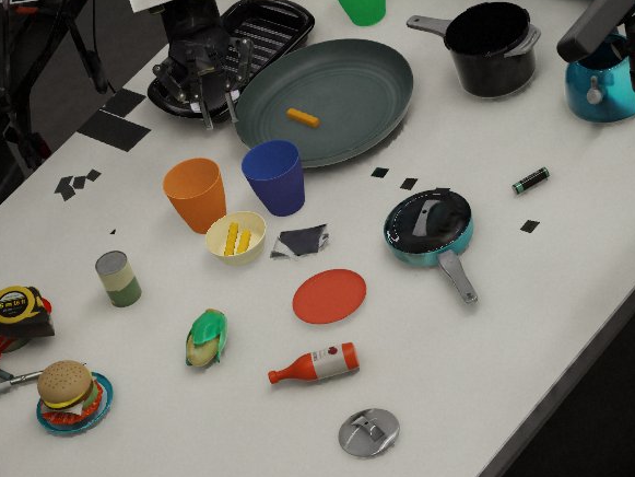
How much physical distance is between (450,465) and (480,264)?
32.7 centimetres

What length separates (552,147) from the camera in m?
3.16

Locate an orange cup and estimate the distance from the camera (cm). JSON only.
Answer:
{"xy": [181, 183], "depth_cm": 322.5}

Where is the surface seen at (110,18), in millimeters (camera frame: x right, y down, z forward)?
(-421, -449, 4985)

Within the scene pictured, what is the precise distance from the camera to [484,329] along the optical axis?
2953mm

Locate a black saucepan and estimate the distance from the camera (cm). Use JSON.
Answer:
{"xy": [484, 45], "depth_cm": 332.2}

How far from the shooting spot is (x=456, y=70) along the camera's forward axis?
10.712ft

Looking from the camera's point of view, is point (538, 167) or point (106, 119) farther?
point (106, 119)

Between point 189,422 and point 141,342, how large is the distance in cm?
17.0

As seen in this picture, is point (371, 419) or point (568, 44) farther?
point (371, 419)

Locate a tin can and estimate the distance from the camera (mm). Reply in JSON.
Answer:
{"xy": [121, 283], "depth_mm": 3132}

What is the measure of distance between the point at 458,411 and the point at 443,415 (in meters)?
0.02

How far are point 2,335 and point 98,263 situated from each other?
0.15 metres

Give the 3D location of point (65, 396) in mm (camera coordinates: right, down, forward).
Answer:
(-308, 193, 2988)

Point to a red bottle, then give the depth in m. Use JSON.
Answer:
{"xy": [312, 371], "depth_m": 2.947}

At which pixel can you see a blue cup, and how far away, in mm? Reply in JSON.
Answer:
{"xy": [281, 158], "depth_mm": 3209}

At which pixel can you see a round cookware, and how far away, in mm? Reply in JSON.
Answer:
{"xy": [421, 210], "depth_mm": 3084}

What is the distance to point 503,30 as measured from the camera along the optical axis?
130.17 inches

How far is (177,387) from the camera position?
3023 mm

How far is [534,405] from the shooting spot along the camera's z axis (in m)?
2.84

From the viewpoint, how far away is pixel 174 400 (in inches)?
118.42

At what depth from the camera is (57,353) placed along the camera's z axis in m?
3.13

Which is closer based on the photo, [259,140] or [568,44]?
[568,44]
